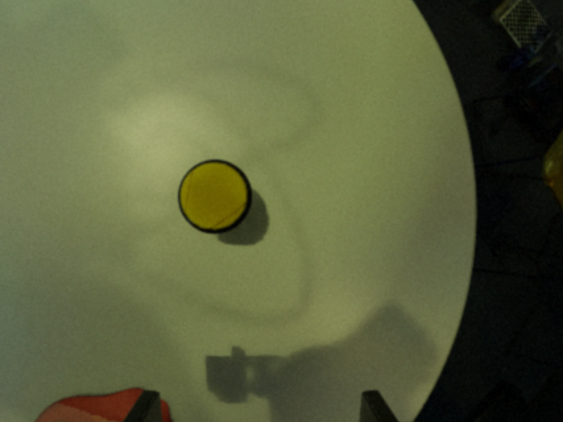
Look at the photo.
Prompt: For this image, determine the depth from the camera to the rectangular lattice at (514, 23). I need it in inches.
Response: It's 59 inches away.

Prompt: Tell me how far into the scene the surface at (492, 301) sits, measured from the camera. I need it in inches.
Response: Its depth is about 62 inches.

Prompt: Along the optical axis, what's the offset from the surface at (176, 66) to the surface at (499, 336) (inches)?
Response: 49 inches more distance.

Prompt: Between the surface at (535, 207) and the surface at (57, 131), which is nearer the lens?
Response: That would be the surface at (57, 131).

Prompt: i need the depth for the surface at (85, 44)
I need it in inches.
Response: Its depth is about 13 inches.

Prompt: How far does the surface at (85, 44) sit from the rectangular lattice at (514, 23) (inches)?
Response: They're about 74 inches apart.

